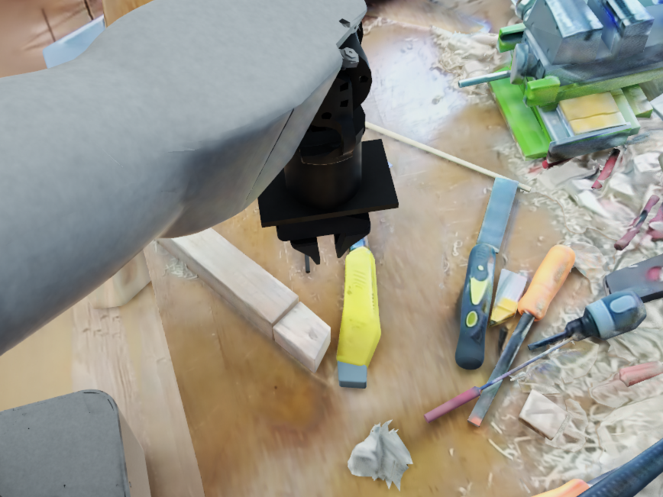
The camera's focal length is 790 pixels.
In terms of distance to the camera, between the blue handled screwdriver at (621, 316) and the spot at pixel (320, 146) the larger belongs to the blue handled screwdriver at (621, 316).
Measured from the camera, the yellow utility knife at (357, 325) is 71.0 cm away.
Judging by eye, the spot at pixel (577, 213) is 78.8 cm from the camera.
The blue-grey bench vise at (590, 63) sits 81.0 cm from the camera.
